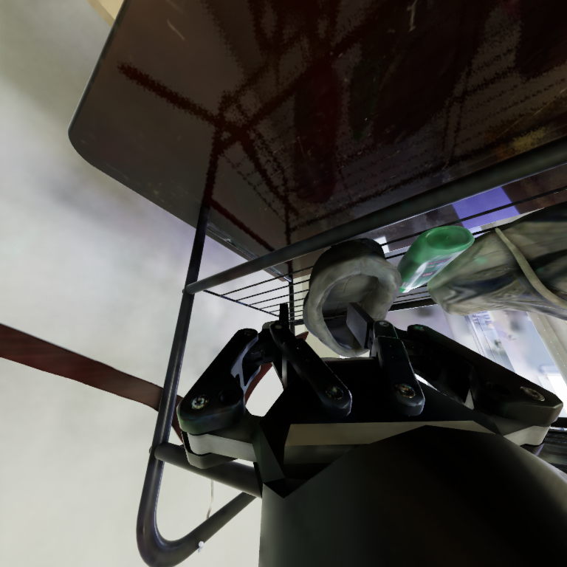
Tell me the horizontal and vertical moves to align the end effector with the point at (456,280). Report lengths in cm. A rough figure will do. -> Right 14 centimetres; up 2 centimetres
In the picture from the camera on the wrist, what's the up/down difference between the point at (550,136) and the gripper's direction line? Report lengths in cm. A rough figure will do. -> Up 18 centimetres
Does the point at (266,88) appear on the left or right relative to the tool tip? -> Left
